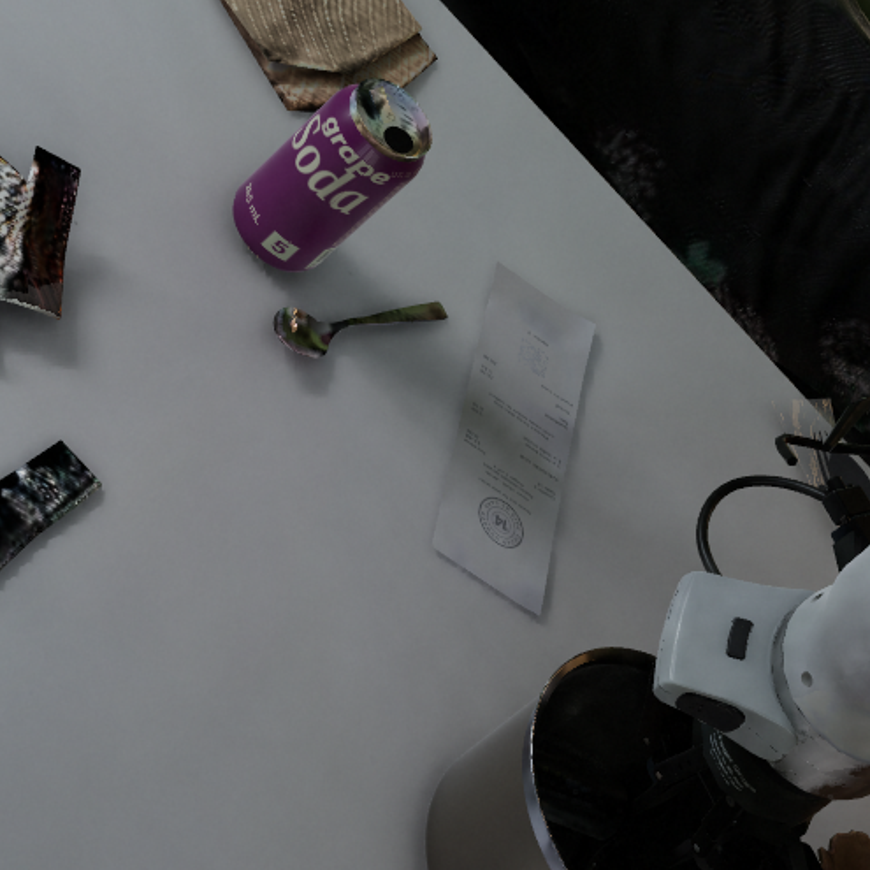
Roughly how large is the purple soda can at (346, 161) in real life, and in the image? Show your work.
Physical span ≈ 13.0 cm
Edge pixels: (253, 252), (412, 98)
Span in pixels = √((412 - 253)² + (252 - 98)²) = 221 px
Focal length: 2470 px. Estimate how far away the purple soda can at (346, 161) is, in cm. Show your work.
Distance = focal length · physical span / span in pixels = 2470 · 13.0 / 221 = 145.3 cm
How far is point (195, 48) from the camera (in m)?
1.527
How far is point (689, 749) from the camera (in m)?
1.247
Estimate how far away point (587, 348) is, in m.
1.586
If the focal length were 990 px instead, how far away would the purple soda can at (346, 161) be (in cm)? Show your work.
Distance = focal length · physical span / span in pixels = 990 · 13.0 / 221 = 58.2 cm
